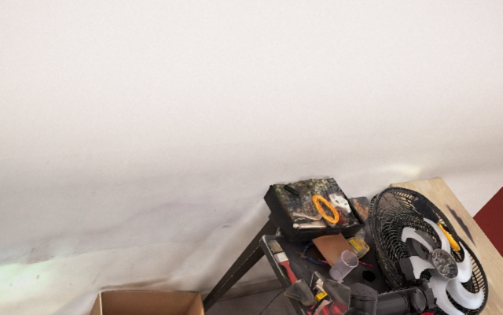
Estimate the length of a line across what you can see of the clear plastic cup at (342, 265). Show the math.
Real size ≈ 11.6 cm
Opposite edges: (331, 277), (354, 254)
Size in the image = sqrt((354 - 331)^2 + (277 - 254)^2) = 33 px
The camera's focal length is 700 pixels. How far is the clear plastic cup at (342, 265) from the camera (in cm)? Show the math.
Depth = focal length * real size / size in the image = 700 * 11.6 / 33 = 246.1 cm
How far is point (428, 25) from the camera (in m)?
2.21
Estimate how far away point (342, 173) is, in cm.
273.5
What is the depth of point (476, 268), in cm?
283.4
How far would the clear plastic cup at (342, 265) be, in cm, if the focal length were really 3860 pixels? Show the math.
Depth = focal length * real size / size in the image = 3860 * 11.6 / 33 = 1356.8 cm
